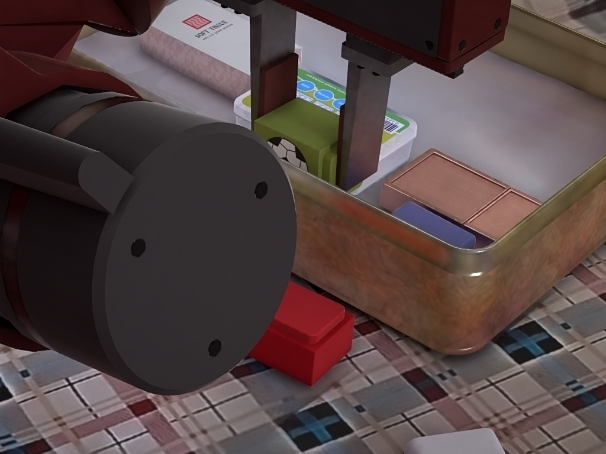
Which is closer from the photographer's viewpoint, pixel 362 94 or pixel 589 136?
pixel 362 94

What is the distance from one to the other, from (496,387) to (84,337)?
1.158 feet

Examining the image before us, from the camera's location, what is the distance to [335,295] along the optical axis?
0.726m

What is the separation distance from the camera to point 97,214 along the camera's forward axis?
0.353 metres

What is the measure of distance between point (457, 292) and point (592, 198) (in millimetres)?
96

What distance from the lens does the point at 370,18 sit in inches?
25.81

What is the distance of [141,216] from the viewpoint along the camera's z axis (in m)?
0.355

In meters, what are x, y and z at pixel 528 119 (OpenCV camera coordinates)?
(0.116, -0.056, 0.831)

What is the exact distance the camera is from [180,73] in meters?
0.854

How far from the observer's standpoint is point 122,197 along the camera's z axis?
0.351m

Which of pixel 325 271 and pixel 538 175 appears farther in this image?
pixel 538 175

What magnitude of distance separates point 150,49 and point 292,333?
0.246m

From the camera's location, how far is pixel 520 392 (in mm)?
684

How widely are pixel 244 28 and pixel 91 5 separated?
38.3 cm

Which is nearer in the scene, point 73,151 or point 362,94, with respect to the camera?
point 73,151

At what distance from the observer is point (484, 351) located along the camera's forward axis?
2.316ft

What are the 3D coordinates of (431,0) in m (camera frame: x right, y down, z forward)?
(0.050, -0.088, 0.631)

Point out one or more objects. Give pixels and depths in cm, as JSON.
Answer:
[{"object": "gold tin box", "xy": [349, 234], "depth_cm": 70.3}]
